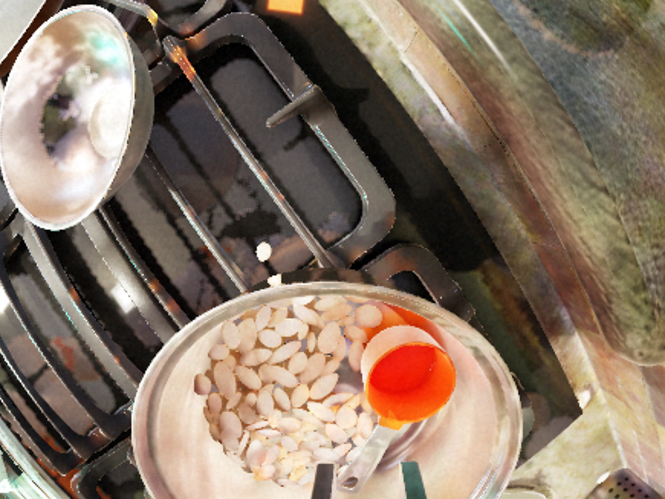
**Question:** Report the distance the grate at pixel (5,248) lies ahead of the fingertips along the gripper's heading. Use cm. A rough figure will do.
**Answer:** About 11 cm, forward only.

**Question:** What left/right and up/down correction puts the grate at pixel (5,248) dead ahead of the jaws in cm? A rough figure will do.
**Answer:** 31 cm to the left and 7 cm up in the gripper's own frame.

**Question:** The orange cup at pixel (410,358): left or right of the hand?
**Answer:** Right!

